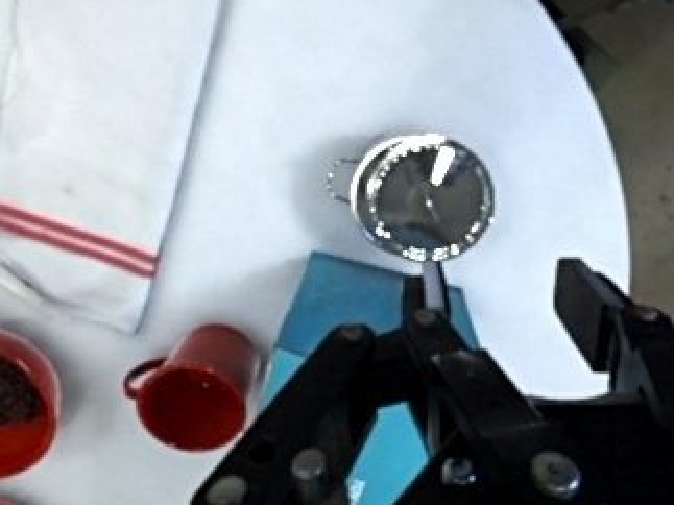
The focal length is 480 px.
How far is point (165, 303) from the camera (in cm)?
46.0
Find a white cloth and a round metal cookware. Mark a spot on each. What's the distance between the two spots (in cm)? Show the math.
White cloth: at (149, 15), depth ~ 37.0 cm
Round metal cookware: at (426, 176), depth ~ 35.9 cm
Difference across the image ~ 24.8 cm
Depth difference = 37.0 - 35.9 = 1.1 cm
Distance = sqrt(difference across the image**2 + depth difference**2) = sqrt(24.8**2 + 1.1**2) = 24.8 cm
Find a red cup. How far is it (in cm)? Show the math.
Location: (170, 410)
Opposite edges: (175, 350), (233, 438)
Apparent size = sqrt((233 - 175)**2 + (438 - 350)**2) = 105 px
Actual size ~ 9.3 cm
Depth = focal length * actual size / apparent size = 480 * 9.3 / 105 = 42.5 cm
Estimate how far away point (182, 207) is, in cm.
42.9
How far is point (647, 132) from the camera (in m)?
1.161
